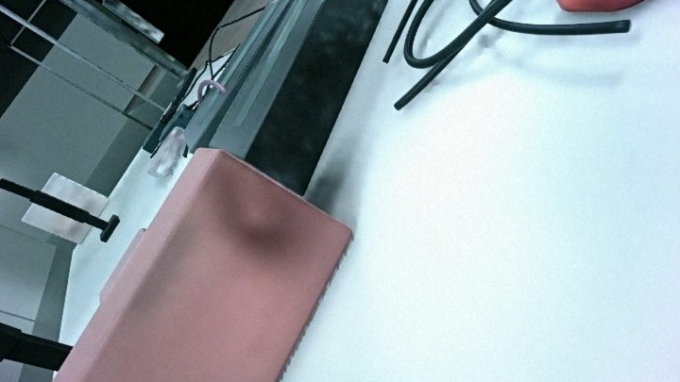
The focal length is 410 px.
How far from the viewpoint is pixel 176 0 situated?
1518 mm

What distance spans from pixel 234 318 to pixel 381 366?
83 millimetres

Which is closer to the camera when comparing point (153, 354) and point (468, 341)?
point (468, 341)

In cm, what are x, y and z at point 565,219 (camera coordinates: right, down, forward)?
(8.9, 1.1, 16.0)

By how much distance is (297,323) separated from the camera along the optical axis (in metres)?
0.241

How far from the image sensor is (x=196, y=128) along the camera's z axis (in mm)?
511

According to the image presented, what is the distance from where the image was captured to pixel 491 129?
21.5 cm

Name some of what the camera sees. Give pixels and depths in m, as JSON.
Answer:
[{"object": "pink box", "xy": [204, 246], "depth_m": 0.208}]

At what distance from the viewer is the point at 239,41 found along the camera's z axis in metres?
0.990

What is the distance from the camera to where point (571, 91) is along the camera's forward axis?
18.9 centimetres

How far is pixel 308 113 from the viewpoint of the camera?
342 mm

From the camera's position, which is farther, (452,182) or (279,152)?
(279,152)

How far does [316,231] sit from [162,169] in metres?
0.633

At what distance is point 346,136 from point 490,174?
155 millimetres

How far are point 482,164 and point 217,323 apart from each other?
0.160 m

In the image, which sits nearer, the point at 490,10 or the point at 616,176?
the point at 616,176

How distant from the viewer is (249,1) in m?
1.231

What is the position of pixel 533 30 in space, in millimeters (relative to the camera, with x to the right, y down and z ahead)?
(96, -80, 202)
